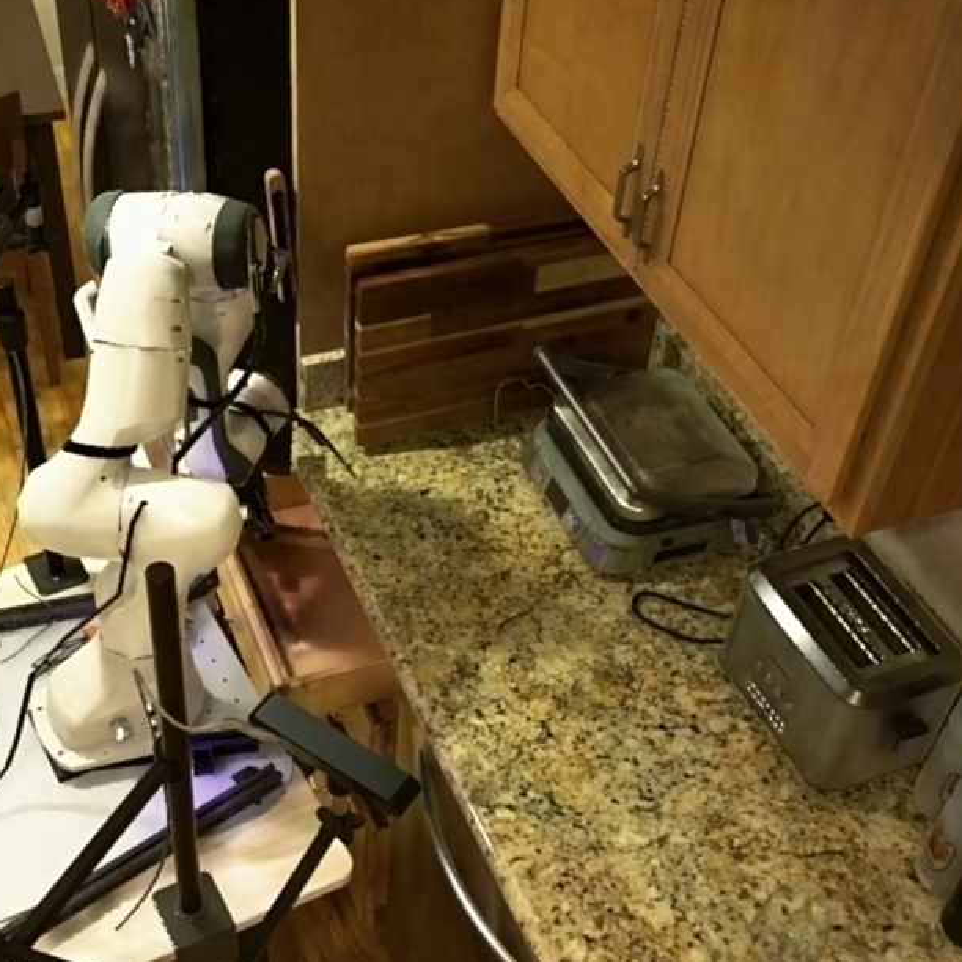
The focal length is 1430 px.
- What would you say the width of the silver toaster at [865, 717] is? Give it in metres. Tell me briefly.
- Width-wise, the silver toaster at [865, 717] comes in at 0.33 meters.
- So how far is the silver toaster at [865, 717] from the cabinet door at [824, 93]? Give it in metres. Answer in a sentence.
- The distance separating the silver toaster at [865, 717] and the cabinet door at [824, 93] is roughly 0.75 meters.
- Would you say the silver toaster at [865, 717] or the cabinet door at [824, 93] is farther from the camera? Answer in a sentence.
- Comparing the cabinet door at [824, 93] and the silver toaster at [865, 717], the more distant object is the silver toaster.
